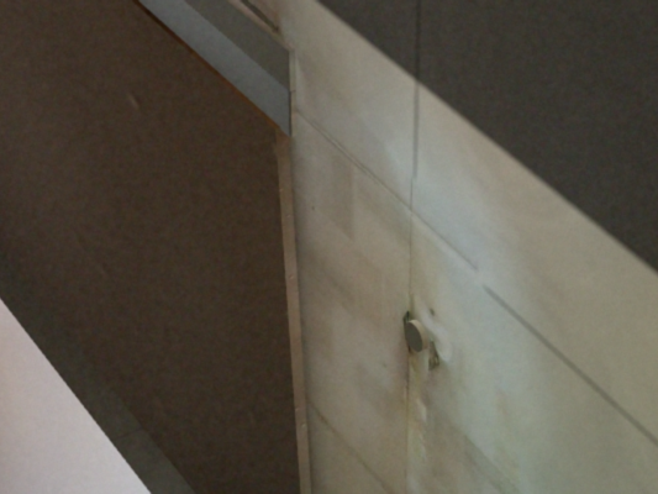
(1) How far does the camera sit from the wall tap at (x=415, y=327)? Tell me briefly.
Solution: It's 1.32 m away.
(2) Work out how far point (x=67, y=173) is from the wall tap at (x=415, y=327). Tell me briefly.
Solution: Approximately 0.69 m.
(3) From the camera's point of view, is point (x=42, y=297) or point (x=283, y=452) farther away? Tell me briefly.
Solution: It would be point (x=42, y=297).
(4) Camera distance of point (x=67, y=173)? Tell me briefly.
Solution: Roughly 1.90 m.
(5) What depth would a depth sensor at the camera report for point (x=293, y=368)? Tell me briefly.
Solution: I'd estimate 1.54 m.
